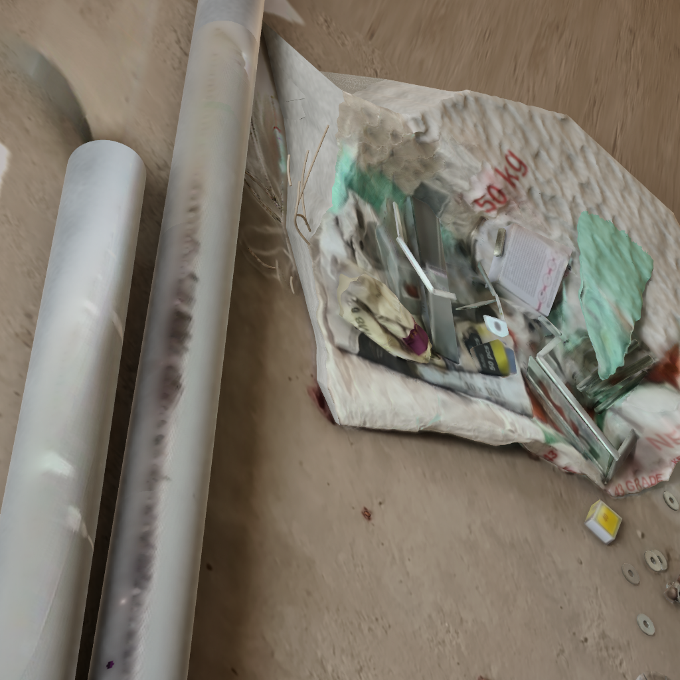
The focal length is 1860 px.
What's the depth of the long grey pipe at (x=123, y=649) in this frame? About 144cm
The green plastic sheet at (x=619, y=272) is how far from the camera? About 228cm
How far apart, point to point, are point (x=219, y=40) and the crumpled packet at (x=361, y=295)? About 33cm
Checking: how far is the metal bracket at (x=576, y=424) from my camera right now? About 217cm
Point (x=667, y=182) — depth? About 283cm
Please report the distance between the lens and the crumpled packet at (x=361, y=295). About 199cm
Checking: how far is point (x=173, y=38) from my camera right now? About 213cm
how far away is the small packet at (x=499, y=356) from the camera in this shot About 214cm
